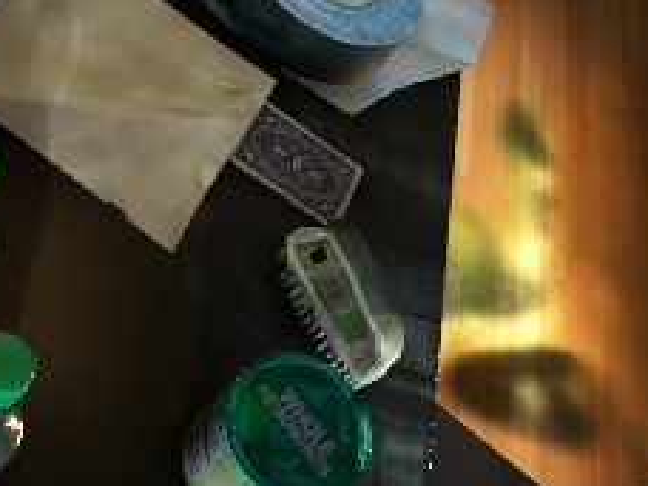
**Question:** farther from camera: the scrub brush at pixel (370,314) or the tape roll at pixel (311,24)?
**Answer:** the tape roll

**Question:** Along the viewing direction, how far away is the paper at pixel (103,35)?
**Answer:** about 68.0 centimetres

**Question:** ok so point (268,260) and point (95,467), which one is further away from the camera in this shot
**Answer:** point (268,260)

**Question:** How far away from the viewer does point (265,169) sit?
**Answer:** about 69.5 centimetres

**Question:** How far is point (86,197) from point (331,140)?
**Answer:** about 19.3 centimetres

